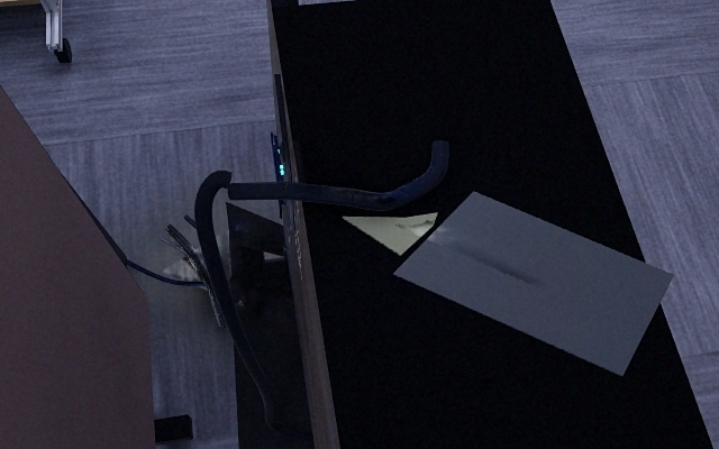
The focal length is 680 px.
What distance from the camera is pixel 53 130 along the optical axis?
112.2 cm

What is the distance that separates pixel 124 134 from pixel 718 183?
1008mm

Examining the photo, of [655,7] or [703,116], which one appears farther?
[655,7]

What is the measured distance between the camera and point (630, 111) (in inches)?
47.96

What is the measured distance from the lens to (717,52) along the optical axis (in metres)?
1.288

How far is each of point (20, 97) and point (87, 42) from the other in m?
0.150

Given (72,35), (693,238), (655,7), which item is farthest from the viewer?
(655,7)

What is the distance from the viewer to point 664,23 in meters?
1.309

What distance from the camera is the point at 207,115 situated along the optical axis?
3.788 feet

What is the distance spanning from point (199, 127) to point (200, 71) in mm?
115

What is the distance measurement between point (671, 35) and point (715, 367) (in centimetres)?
63.6

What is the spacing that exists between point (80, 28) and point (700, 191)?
1114 millimetres

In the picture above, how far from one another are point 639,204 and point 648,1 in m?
0.453

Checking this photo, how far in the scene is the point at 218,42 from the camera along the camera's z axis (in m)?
1.218

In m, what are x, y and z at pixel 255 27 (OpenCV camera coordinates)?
(-0.188, -0.357, 1.237)

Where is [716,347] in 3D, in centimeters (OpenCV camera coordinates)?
(54.7, 18.9, 104.8)

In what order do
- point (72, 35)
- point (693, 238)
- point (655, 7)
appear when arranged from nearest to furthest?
point (693, 238) → point (72, 35) → point (655, 7)

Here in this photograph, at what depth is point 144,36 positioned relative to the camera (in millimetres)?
1212

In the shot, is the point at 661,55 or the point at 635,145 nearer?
the point at 635,145

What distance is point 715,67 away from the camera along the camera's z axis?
127.3 centimetres

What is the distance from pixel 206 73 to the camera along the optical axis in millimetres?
1189

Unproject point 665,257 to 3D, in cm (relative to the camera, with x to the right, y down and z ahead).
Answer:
(49.5, 5.4, 110.4)

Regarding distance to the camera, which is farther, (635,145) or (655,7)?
(655,7)
